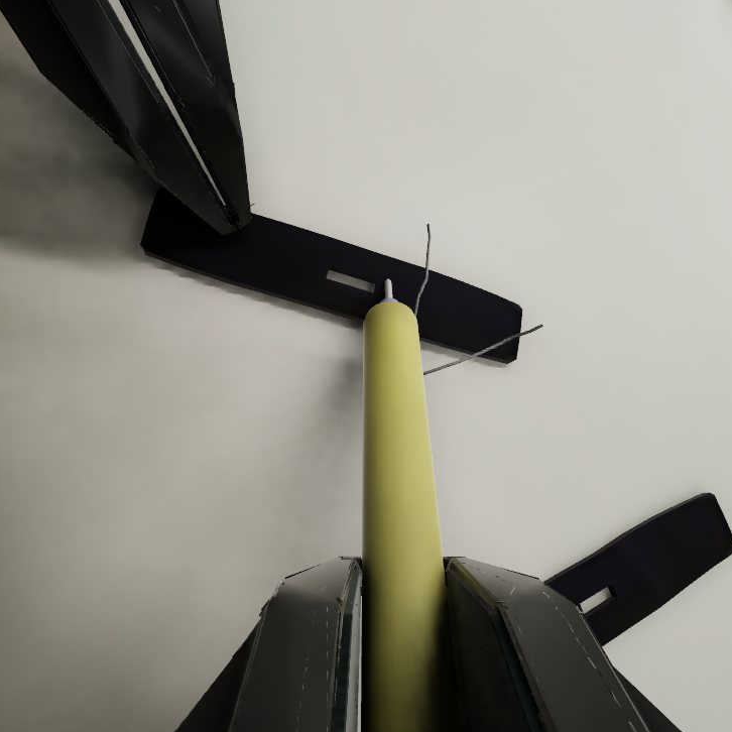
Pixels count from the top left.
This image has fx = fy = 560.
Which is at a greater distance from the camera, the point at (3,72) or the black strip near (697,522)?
the black strip near (697,522)
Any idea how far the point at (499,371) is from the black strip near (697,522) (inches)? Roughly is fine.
3 inches
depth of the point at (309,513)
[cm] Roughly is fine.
12 centimetres
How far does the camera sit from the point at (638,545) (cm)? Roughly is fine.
14 centimetres
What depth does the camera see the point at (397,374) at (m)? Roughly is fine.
0.10 metres
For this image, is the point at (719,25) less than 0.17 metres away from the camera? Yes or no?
no
